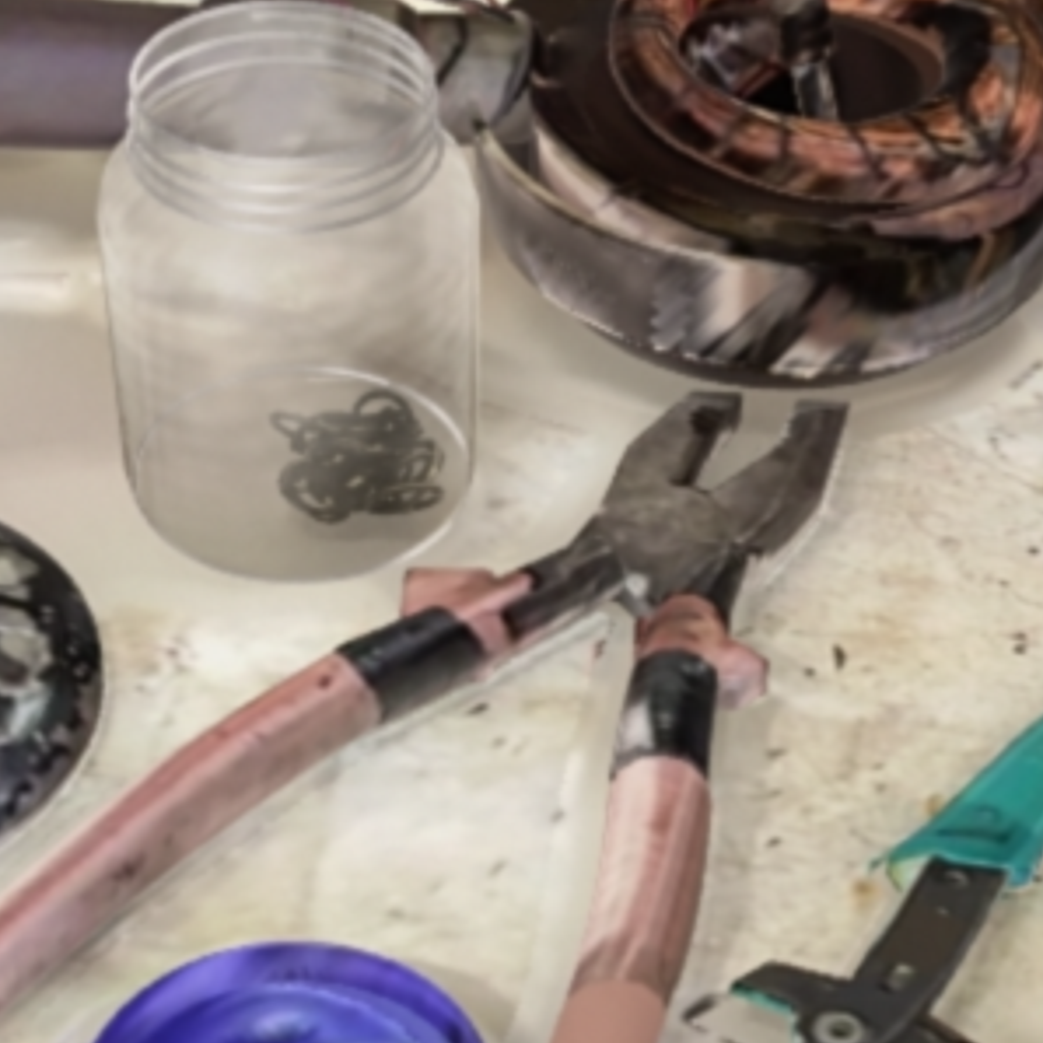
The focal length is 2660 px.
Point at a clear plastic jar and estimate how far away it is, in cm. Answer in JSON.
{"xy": [344, 169], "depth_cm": 51.4}
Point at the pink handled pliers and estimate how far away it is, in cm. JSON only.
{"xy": [40, 918], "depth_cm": 49.0}
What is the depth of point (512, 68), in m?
0.621
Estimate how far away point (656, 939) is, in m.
0.491
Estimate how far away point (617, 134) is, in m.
0.608
